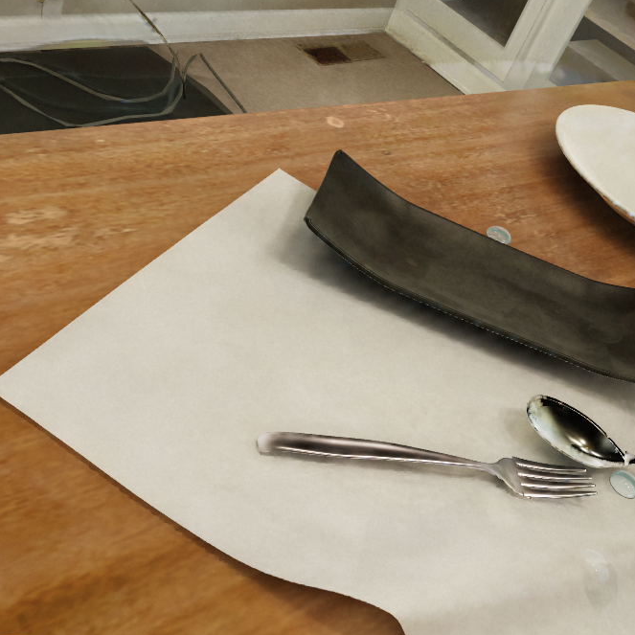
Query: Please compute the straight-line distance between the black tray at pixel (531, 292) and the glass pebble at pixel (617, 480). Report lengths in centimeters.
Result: 15.0 cm.
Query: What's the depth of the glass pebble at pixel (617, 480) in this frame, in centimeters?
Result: 46.5 cm.
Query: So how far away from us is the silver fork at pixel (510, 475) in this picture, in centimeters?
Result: 44.7 cm.
